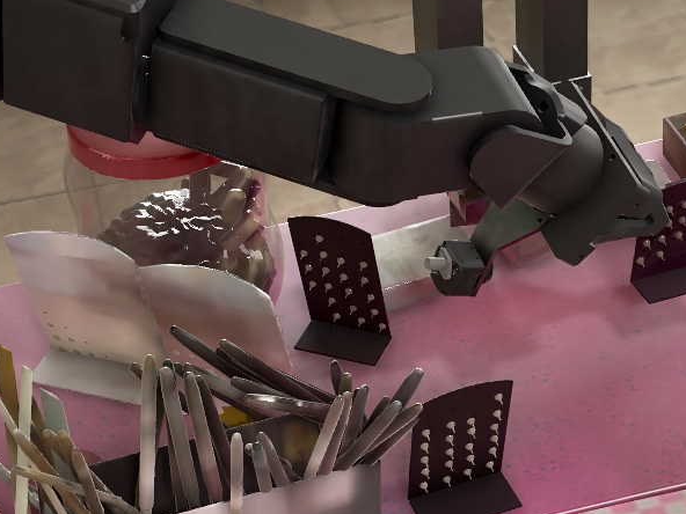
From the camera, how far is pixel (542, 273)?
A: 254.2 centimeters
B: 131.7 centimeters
B
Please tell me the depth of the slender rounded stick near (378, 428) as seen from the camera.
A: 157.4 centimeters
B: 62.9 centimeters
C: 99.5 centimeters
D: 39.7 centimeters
C
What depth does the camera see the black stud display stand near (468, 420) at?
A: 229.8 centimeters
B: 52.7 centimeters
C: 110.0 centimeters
C
